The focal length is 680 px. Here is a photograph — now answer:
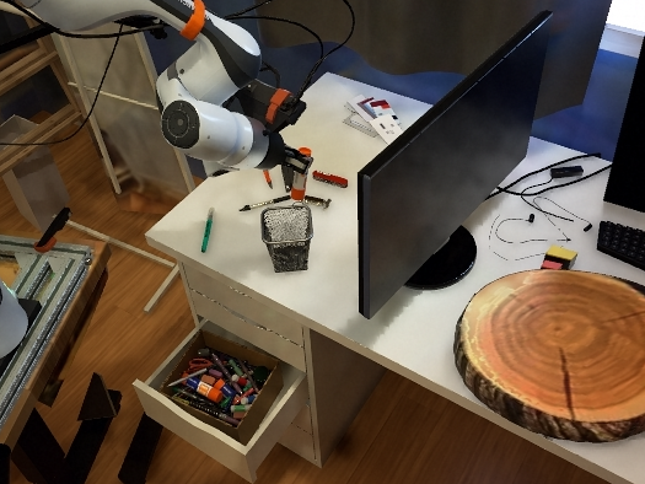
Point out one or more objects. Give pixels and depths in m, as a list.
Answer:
- black monitor (498,95): 1.193 m
- wood slice (508,350): 1.186 m
- metal mesh basket (296,259): 1.423 m
- drawer (210,311): 1.599 m

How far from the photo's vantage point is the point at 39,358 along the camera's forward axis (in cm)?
121.4

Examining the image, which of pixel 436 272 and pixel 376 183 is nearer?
pixel 376 183

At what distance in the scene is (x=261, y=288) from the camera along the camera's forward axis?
1376mm

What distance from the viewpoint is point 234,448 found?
1415 mm

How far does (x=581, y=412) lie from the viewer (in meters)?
1.101

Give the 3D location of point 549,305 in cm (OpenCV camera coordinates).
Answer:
(41.4, 11.6, 125.0)

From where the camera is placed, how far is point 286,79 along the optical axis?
207.8cm

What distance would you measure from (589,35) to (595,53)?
0.184 feet

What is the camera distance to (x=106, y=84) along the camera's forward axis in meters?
2.112

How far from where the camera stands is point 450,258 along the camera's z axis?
4.556ft

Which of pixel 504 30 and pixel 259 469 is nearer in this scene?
pixel 504 30

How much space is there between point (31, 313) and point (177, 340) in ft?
3.199

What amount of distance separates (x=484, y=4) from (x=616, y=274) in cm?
63.2

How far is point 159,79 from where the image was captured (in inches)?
41.90

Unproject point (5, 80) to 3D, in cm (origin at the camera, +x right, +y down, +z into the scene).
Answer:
(-102.3, -52.1, 215.5)

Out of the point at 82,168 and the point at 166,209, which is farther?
the point at 82,168

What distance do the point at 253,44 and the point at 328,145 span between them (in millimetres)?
664
